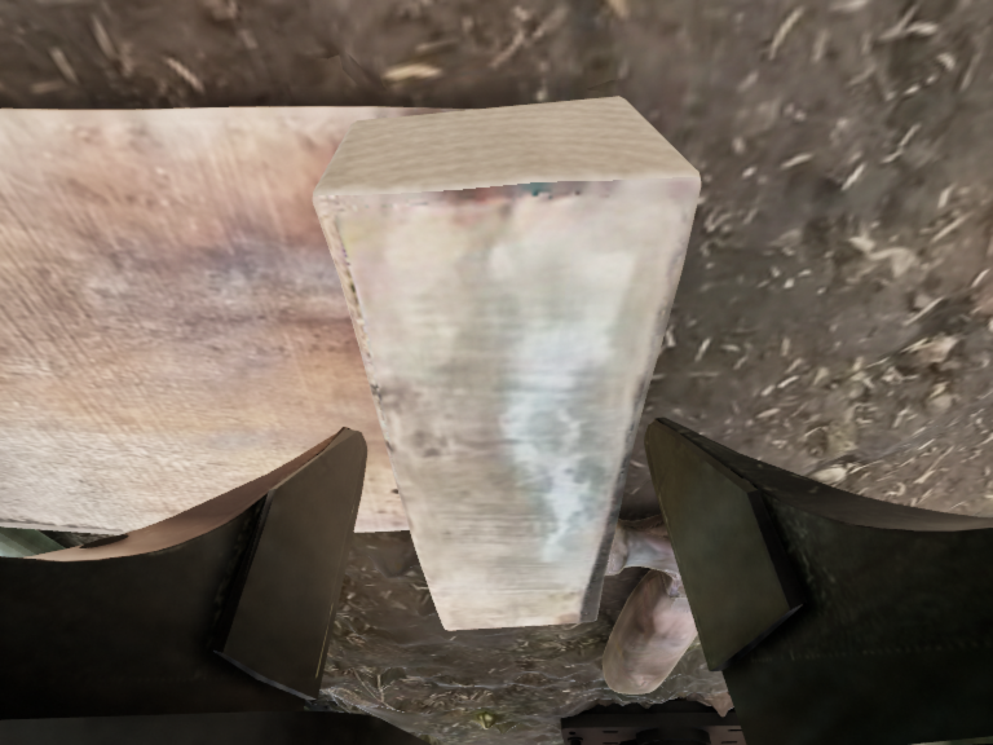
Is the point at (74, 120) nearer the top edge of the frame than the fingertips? Yes.
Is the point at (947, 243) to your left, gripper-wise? no
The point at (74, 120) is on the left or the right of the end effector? I'd say left.
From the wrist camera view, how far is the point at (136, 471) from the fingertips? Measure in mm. About 154 millimeters.
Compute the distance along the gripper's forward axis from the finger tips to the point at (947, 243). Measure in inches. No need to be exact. Still 2 inches.
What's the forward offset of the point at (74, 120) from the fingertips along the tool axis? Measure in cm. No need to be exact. 3 centimeters more.
